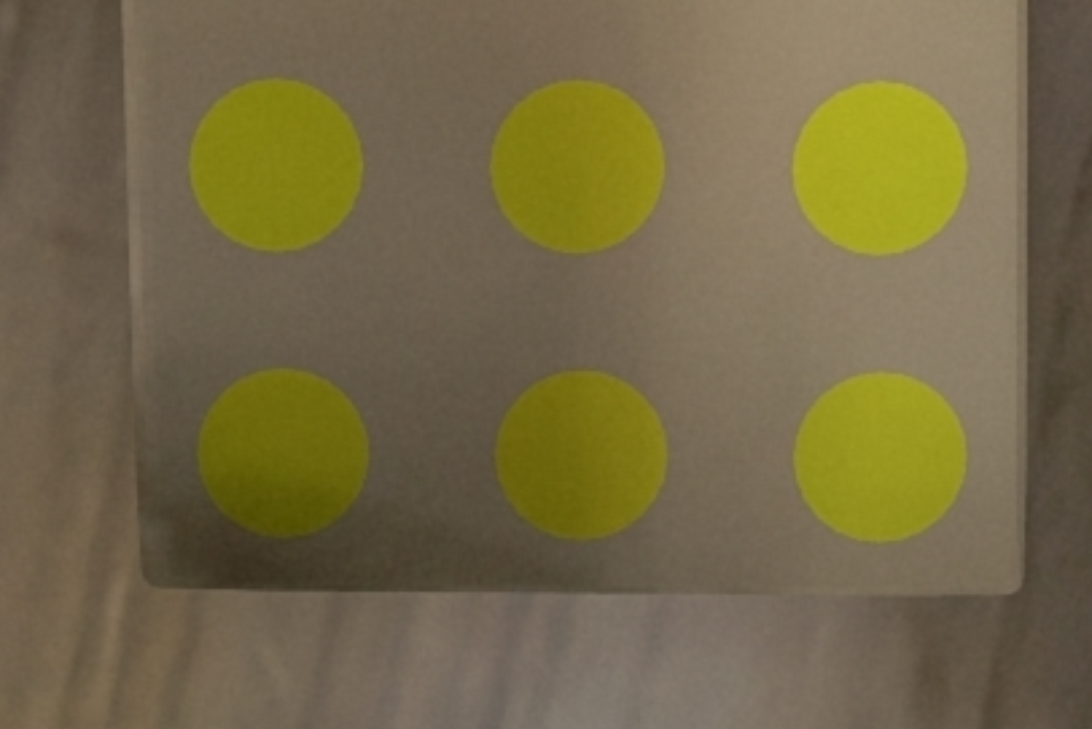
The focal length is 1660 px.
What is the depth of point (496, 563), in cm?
10.6
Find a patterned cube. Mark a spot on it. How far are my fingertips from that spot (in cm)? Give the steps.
Where the fingertips would meet: pixel (593, 503), depth ≈ 10.1 cm
Patterned cube: pixel (555, 259), depth ≈ 10.5 cm
Forward = object depth − fingertip depth = 10.5 − 10.1 = 0.4 cm
Right of the fingertips ≈ -0.2 cm
Down from the fingertips ≈ -1.4 cm
Straight-line distance = √(forward² + right² + down²) = √(0.4² + (-0.2)² + (-1.4)²) = 1.5 cm
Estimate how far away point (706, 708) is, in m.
0.165
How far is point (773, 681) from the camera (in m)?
0.165
